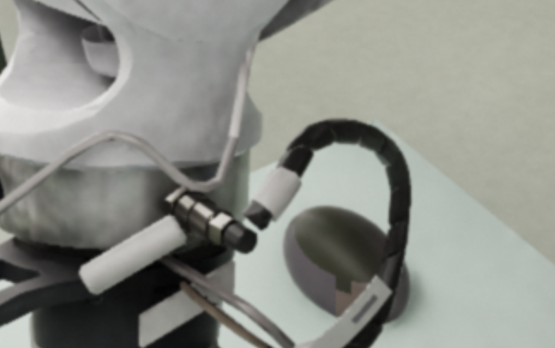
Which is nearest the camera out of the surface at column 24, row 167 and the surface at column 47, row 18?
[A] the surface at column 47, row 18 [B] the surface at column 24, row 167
B
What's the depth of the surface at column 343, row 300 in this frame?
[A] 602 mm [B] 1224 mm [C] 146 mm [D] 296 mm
A
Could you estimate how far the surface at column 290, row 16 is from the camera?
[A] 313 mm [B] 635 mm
A
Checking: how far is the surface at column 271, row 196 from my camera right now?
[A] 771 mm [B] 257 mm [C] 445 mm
B
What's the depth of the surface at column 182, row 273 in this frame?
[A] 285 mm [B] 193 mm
A
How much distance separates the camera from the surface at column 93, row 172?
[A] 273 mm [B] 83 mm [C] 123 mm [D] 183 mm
A
